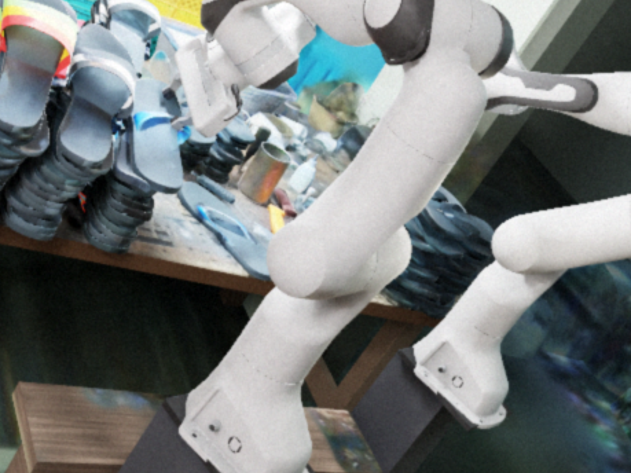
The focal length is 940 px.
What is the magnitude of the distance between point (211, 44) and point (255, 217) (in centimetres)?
49.3

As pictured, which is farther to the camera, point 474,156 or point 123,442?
point 474,156

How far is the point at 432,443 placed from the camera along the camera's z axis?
6.440 feet

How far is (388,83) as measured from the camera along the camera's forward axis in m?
2.64

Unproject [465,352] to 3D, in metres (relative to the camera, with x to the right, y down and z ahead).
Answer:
(0.285, 0.220, 1.804)

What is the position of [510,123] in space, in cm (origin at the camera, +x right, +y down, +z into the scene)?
(49.1, -28.5, 235.6)

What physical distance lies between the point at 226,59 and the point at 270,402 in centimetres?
58.6

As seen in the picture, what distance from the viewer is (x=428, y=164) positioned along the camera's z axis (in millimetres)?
1155

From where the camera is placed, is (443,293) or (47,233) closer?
(47,233)

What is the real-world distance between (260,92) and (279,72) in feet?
2.85

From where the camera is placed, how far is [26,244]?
1.55 m

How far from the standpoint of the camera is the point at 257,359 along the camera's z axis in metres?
1.30

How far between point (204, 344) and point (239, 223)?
35.77 inches

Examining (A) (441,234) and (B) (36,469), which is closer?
(B) (36,469)

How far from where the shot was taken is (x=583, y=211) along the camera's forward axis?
166.5cm

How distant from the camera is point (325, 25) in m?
1.33

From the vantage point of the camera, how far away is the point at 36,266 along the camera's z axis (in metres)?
2.59
